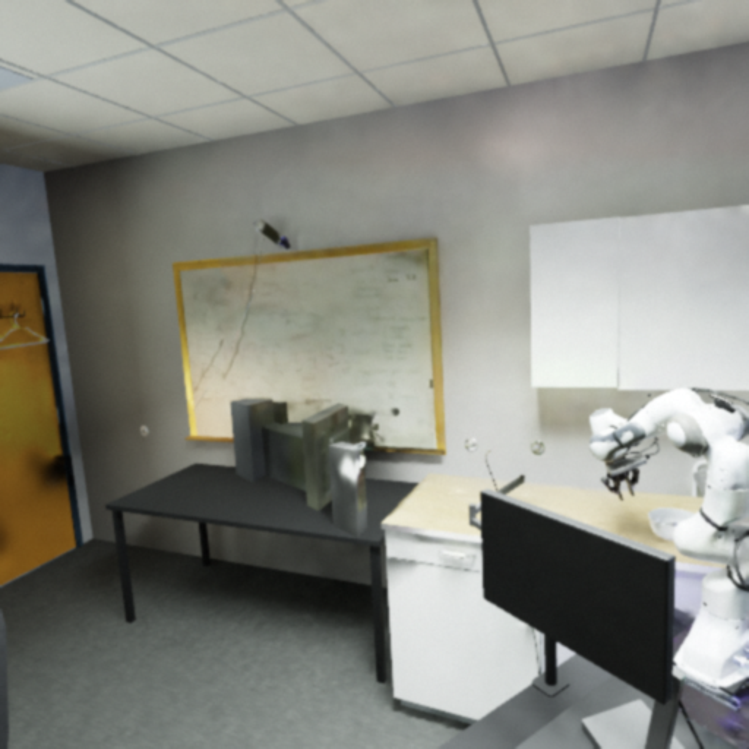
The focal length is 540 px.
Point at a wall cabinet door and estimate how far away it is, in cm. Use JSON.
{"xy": [572, 337], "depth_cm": 247.1}
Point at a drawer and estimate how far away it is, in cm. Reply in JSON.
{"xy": [451, 550], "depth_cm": 214.8}
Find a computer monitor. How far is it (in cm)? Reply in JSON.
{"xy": [590, 600], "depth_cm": 114.1}
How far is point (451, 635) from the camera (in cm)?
220.6
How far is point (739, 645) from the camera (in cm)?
143.6
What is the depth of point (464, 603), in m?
2.16
